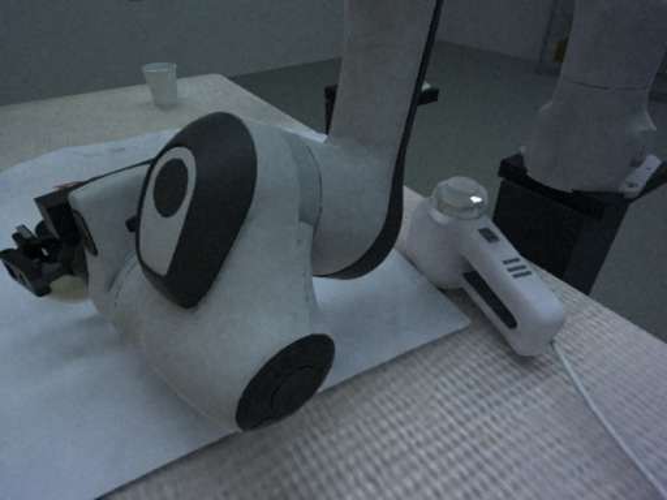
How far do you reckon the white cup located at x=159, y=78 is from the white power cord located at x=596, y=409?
approx. 971mm
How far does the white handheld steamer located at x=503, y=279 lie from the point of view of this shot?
approx. 387mm
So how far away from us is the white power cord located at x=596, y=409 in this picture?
approx. 328mm
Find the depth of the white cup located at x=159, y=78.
approx. 943mm
